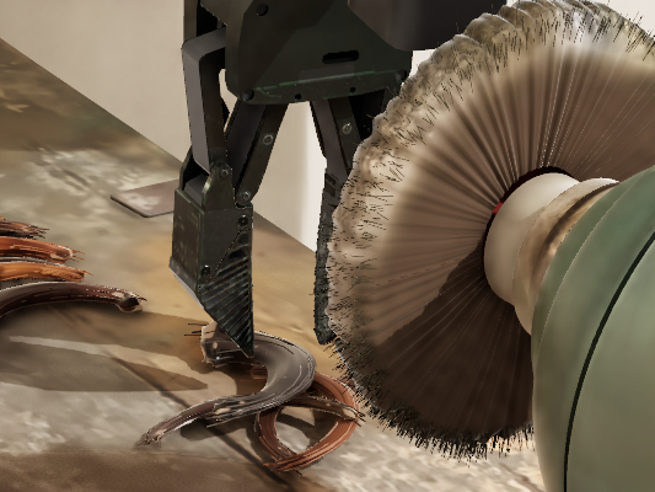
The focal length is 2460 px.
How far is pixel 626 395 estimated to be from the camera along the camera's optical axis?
0.697 metres

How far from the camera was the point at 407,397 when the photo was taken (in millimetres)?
841

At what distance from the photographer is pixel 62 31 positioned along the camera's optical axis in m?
1.711

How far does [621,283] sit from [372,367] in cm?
13.9

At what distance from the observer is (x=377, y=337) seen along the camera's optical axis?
0.821 meters

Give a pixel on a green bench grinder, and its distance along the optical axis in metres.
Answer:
(569,130), 0.844 metres

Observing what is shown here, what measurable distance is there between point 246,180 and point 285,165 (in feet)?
2.856

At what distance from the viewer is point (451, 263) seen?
0.830 metres

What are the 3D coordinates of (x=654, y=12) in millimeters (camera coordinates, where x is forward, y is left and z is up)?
(2041, -272, 194)

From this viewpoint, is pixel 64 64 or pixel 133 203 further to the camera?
pixel 64 64

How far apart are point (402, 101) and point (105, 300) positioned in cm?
35.0

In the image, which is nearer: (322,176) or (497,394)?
(497,394)

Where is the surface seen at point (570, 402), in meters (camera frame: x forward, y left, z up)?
(0.718, -0.071, -0.046)

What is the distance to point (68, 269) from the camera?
3.770 ft

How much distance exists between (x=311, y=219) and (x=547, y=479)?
3.850ft

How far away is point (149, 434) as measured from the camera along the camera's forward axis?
3.329 ft

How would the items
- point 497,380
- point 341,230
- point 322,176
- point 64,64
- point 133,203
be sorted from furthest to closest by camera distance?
point 322,176 > point 64,64 > point 133,203 > point 497,380 > point 341,230

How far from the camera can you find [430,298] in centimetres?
82.9
